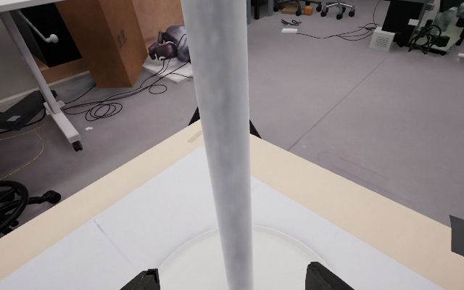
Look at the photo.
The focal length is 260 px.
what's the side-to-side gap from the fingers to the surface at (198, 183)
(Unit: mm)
48 to the left

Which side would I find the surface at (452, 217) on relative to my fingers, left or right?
right

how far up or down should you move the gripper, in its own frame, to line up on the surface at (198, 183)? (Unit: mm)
110 down

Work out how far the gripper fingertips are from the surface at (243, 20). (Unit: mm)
83

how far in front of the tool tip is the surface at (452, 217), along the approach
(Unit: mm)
237

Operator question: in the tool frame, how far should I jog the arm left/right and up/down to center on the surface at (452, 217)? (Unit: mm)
301 to the right, then 136 down

